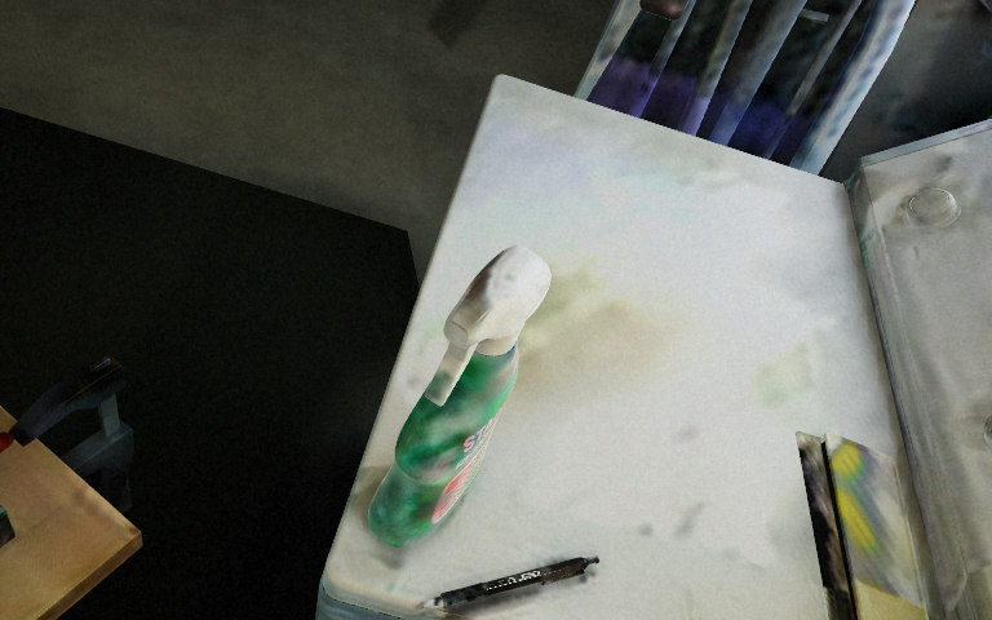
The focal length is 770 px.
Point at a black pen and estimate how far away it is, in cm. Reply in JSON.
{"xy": [557, 570], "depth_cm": 58.7}
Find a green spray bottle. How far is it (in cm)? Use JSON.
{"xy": [417, 490], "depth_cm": 52.3}
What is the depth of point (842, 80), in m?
1.255
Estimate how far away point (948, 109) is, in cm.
149.5
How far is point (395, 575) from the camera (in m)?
0.566
